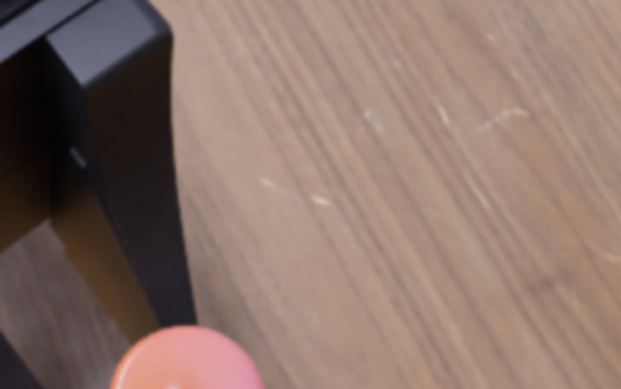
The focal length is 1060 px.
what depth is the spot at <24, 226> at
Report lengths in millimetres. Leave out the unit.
261

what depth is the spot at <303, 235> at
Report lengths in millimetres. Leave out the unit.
342

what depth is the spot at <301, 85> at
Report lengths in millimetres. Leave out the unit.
364

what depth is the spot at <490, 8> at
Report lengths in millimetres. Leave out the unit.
386

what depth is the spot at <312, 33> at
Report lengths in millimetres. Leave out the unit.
373

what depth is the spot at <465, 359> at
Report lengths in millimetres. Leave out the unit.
333

